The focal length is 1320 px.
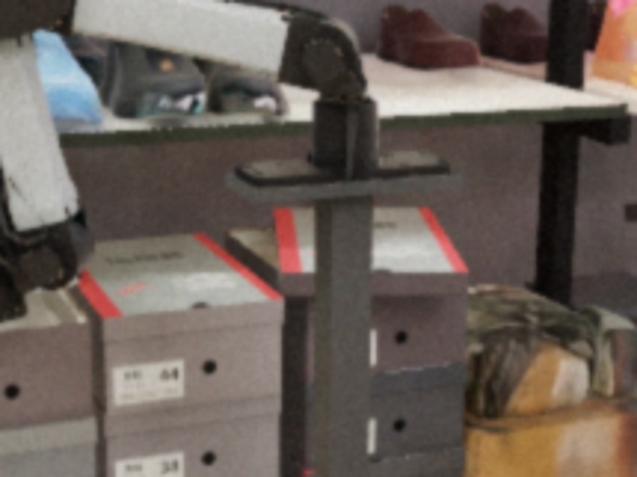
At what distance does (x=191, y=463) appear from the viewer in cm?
159.2

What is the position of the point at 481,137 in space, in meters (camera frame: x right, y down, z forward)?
(0.293, -0.182, 2.382)

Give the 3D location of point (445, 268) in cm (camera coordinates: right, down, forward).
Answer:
(15.5, 3.6, 161.5)

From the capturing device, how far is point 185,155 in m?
2.18

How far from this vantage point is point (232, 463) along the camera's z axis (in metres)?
1.61

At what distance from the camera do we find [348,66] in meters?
1.18

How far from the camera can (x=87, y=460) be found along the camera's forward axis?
1.53 meters

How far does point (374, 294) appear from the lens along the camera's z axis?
1601 millimetres

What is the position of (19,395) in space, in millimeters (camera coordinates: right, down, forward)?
(-337, 177, 1483)

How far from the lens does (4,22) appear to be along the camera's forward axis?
3.908 feet

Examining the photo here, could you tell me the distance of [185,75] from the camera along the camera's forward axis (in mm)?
1542

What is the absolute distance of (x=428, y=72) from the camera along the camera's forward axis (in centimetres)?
202.3
